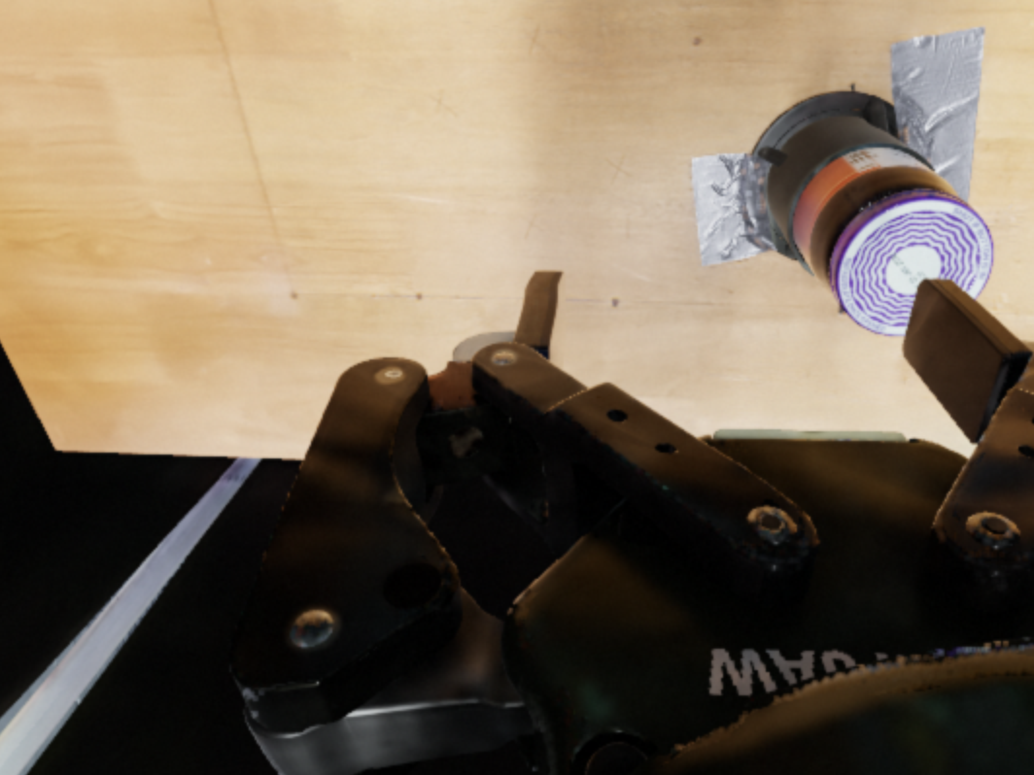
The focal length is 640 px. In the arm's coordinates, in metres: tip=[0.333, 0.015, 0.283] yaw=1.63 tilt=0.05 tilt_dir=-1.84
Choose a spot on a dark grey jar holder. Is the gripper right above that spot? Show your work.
Dark grey jar holder: at (735, 212)
Spot straight below the gripper: (680, 115)
Offset right in the picture ~ 0.039 m
Offset up in the picture ~ -0.058 m
Picture right, in the arm's axes = (cos(yaw), sin(yaw)) = (cos(1.63), sin(1.63)) = (-0.059, 0.998)
Picture up, in the arm's axes = (-sin(yaw), cos(yaw)) = (-0.998, -0.059)
Move = offset right * picture right + offset up * picture up = 0.039 * (-0.059, 0.998) + (-0.058) * (-0.998, -0.059) = (0.056, 0.042) m
Goal = tip + move = (0.333, 0.015) + (0.056, 0.042) = (0.389, 0.057) m
Length of the move = sqrt(0.056**2 + 0.042**2) = 0.070 m
Lined up (within 0.02 m)? 0.070 >= 0.02, so no
